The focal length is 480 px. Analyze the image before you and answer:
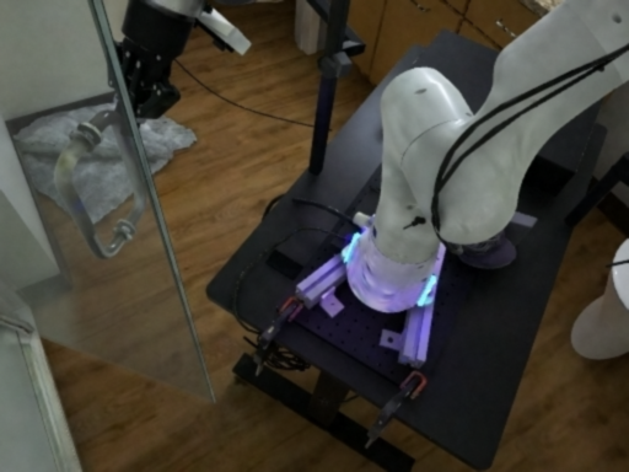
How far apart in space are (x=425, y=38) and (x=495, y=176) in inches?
60.98

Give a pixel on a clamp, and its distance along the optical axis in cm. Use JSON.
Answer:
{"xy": [385, 411], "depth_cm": 78.0}

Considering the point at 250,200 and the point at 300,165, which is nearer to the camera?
the point at 250,200

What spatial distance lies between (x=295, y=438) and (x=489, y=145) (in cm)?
123.1

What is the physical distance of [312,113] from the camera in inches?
90.50

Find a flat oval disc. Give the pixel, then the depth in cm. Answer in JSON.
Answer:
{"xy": [498, 257], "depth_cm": 95.5}

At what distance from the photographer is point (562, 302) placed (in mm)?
1846

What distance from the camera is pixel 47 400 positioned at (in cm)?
146.9

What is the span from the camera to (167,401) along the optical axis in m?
1.510

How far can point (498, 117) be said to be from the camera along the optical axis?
1.697 ft

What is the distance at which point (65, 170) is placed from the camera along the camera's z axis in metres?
0.557

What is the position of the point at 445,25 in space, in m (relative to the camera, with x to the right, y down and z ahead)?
(0.481, -0.775, 1.766)

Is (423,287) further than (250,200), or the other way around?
(250,200)

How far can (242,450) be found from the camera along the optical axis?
1.452 meters

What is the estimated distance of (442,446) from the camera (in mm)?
810

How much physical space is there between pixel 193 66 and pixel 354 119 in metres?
1.486

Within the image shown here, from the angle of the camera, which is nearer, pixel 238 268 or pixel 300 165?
pixel 238 268

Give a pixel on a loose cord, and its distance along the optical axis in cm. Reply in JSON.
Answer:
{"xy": [305, 202], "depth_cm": 102.0}

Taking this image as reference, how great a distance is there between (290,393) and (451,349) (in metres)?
0.722

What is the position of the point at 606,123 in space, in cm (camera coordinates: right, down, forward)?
(119.0, -45.8, 195.6)
